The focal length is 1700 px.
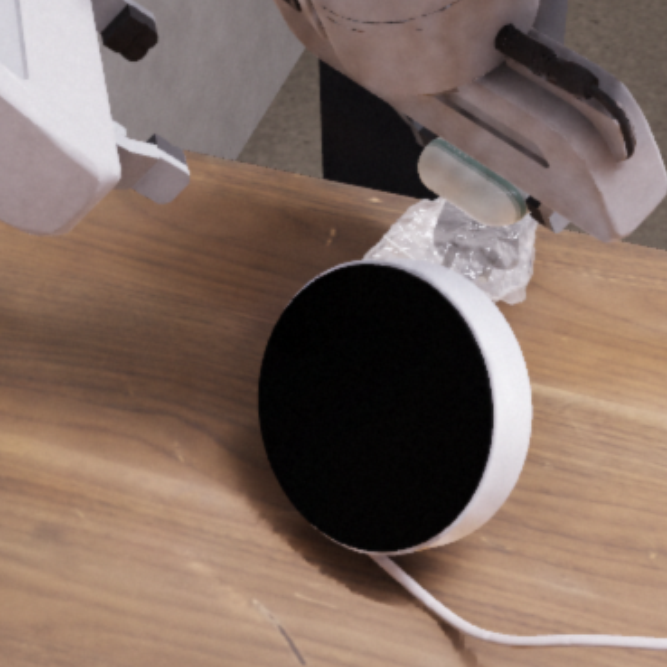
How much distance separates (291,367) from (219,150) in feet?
4.968

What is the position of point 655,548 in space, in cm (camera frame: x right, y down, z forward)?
(13.4, 9.0, 72.2)

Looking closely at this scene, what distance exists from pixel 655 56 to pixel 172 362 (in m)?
1.737

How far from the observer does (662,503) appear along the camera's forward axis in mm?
739

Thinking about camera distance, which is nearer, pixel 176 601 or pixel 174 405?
pixel 176 601

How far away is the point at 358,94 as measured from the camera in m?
1.155

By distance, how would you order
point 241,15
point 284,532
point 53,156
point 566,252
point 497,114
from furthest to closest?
point 241,15 → point 566,252 → point 284,532 → point 497,114 → point 53,156

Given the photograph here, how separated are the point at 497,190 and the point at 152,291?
184 millimetres

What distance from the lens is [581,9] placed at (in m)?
2.492

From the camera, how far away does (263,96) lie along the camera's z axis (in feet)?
7.597

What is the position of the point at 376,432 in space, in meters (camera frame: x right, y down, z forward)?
(0.017, 0.040, 0.690)

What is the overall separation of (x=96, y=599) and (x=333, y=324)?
0.151 metres

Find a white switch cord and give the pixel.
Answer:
(456, 624)

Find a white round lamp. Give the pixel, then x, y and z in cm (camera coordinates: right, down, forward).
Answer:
(351, 440), at (0.7, 4.3, 69.8)

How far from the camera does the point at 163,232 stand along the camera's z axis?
86.8cm

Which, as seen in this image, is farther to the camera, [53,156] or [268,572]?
[268,572]

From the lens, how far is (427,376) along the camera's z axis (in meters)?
0.674

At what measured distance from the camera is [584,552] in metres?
0.721

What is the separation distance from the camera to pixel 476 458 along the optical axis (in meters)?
0.661
